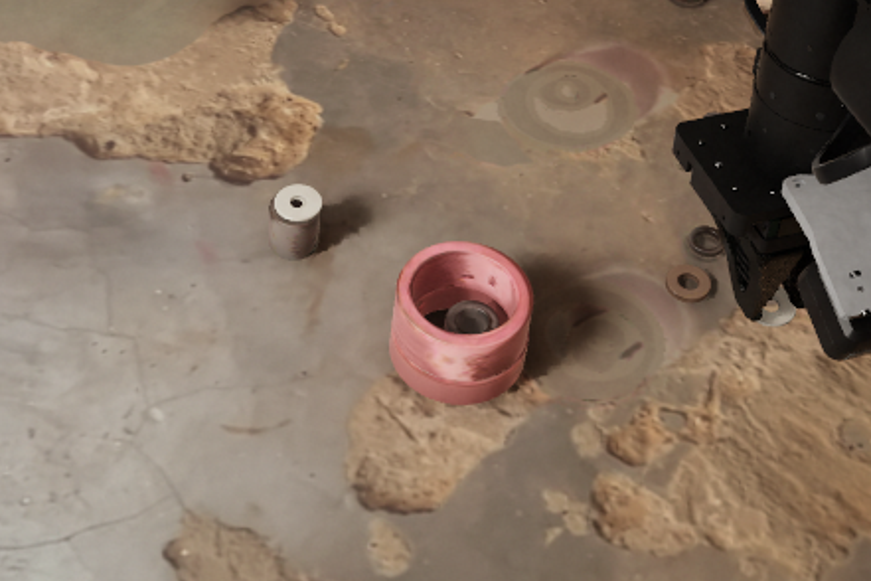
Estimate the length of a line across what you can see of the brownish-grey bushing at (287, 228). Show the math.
Actual size ~ 2.8 cm
Edges: (269, 228), (319, 228)
Size in pixels = 319 - 269 = 50 px
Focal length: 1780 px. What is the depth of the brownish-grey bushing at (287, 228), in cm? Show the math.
Distance = focal length * actual size / size in pixels = 1780 * 2.8 / 50 = 99.7 cm
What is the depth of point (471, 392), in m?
0.91
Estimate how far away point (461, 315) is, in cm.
92.8
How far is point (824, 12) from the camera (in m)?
0.71
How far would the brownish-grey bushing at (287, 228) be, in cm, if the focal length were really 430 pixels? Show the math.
Distance = focal length * actual size / size in pixels = 430 * 2.8 / 50 = 24.1 cm
